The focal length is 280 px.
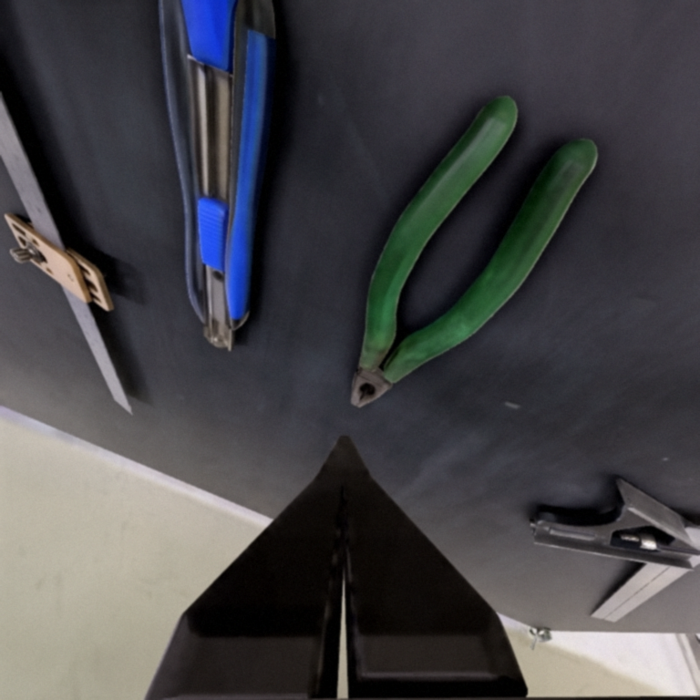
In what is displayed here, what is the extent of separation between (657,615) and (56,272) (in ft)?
2.09

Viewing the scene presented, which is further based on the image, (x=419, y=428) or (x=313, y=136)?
(x=419, y=428)

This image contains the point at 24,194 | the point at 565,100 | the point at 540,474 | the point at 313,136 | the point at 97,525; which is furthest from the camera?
the point at 97,525

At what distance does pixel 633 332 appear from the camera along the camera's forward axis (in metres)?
0.13

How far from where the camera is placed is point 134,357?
0.25 m

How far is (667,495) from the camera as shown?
186 mm

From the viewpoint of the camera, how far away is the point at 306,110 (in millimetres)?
106

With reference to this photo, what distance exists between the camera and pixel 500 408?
176 mm

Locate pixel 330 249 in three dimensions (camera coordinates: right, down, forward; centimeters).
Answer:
(-1.0, -4.9, 13.8)

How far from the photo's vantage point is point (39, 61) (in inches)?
4.69

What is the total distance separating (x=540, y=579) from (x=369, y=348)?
38.5 centimetres

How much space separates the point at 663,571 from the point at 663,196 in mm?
309

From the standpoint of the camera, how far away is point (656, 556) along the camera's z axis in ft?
0.69

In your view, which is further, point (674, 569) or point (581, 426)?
point (674, 569)

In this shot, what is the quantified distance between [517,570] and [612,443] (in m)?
0.26

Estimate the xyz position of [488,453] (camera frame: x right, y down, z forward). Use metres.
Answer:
(0.102, 0.076, 0.207)

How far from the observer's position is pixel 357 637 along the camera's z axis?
0.04 m
